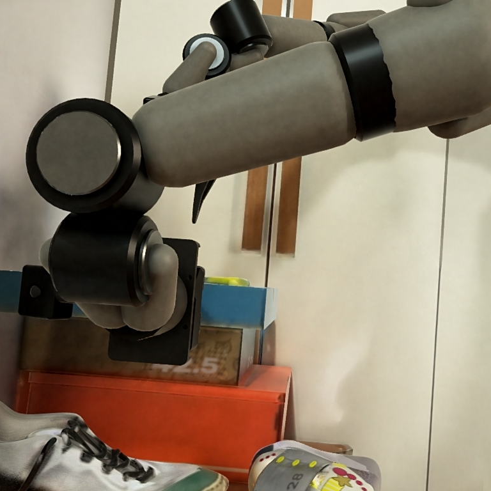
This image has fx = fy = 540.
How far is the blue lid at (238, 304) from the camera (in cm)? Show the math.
True size ~ 4.2 cm
Opposite edges: (237, 327), (240, 285)
Size in the image = sqrt((240 - 237)**2 + (327 - 285)**2) = 42 px
Depth = focal length * true size / size in the image = 540 * 4.2 / 42 = 54.0 cm
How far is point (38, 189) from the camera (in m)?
0.292
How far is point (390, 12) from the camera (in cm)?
30.0
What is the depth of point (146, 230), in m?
0.332
